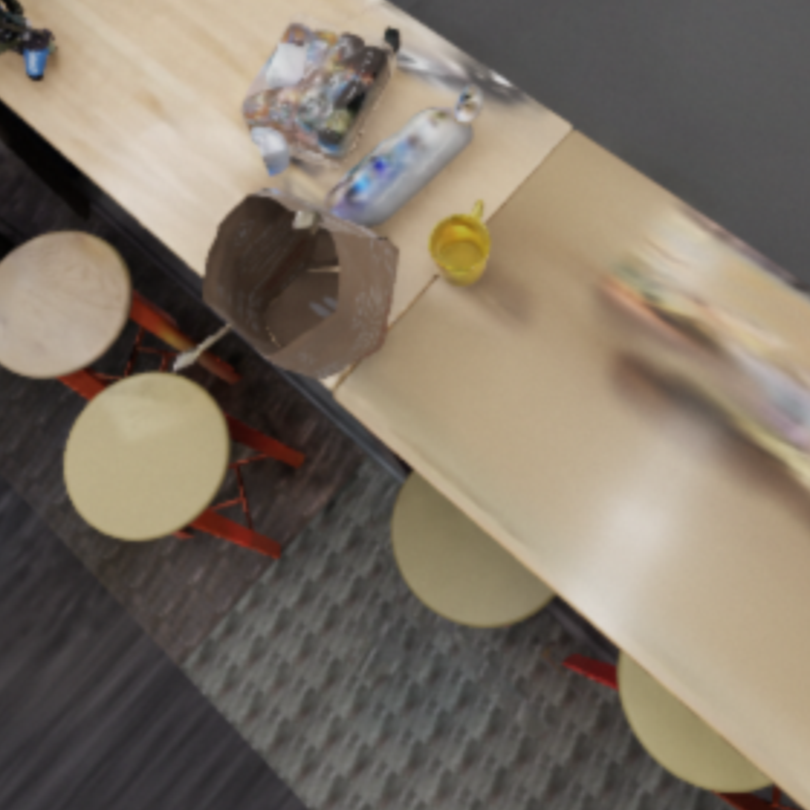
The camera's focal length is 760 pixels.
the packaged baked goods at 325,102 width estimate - 0.2 m
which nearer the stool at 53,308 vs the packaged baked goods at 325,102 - The packaged baked goods
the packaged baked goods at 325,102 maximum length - 0.3 m
